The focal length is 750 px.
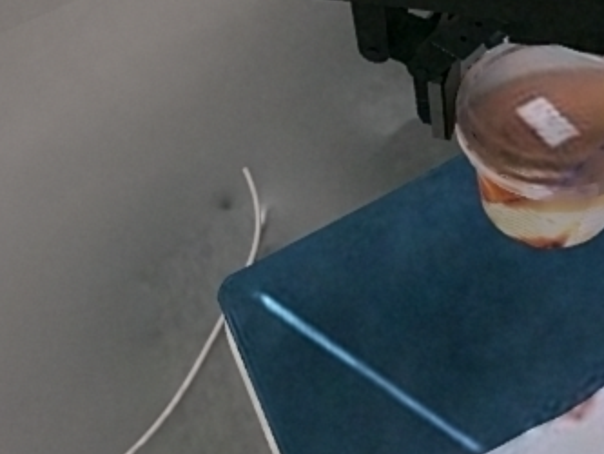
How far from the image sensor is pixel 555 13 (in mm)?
136

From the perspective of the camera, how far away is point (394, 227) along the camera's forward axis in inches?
17.89

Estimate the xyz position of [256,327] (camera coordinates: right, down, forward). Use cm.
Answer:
(-2.5, 5.6, 43.9)

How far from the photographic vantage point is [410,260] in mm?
440

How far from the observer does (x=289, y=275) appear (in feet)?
1.486

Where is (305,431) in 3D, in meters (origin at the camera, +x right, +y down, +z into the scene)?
(0.003, 0.104, 0.402)

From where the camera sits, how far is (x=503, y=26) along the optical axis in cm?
23.3

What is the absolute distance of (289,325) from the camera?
1.429 ft

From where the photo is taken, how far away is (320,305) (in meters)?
0.438

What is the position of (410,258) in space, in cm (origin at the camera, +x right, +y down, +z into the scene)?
(6.5, 1.7, 44.1)

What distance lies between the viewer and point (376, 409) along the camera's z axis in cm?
40.0

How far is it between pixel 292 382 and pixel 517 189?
19.5 cm

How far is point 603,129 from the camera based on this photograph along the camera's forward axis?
0.271 meters
